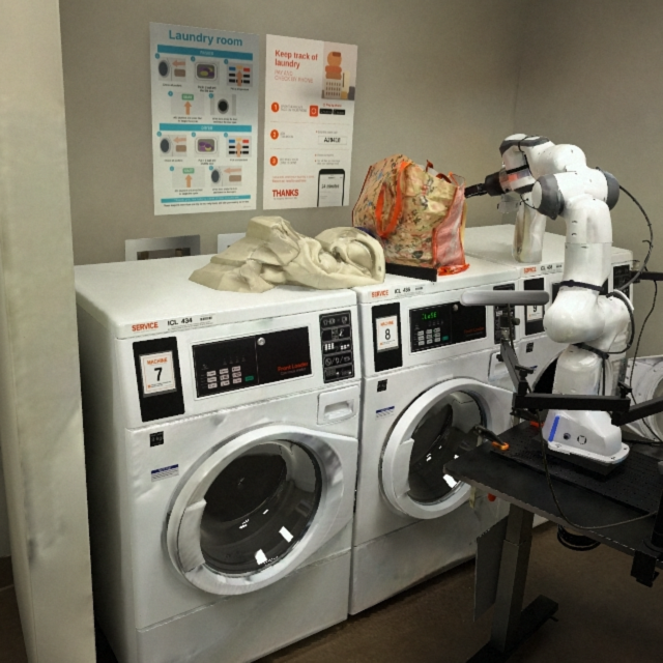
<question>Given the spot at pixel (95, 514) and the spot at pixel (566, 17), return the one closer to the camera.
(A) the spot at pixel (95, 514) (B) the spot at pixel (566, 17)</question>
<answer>A</answer>
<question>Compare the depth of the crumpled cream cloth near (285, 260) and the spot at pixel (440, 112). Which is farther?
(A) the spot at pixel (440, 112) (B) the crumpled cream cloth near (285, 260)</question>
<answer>A</answer>
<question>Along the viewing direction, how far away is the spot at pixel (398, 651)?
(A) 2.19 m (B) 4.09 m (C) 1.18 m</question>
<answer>A</answer>
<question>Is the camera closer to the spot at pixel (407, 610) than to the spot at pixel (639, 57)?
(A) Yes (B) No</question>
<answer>A</answer>
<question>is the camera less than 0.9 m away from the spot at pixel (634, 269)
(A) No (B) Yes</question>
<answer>A</answer>
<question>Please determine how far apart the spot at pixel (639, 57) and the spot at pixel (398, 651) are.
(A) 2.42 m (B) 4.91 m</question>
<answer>A</answer>
